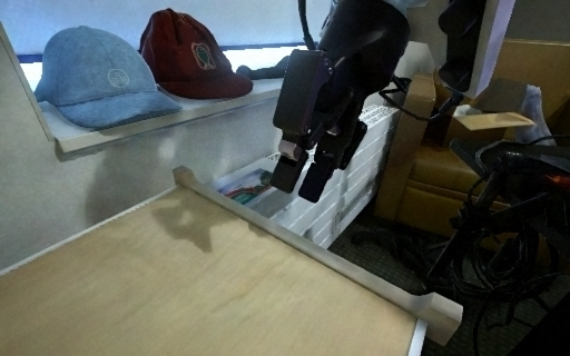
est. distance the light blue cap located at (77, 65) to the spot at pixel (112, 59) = 0.05 metres
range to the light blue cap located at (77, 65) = 0.37 metres
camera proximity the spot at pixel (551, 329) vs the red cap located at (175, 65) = the spot at pixel (551, 329)
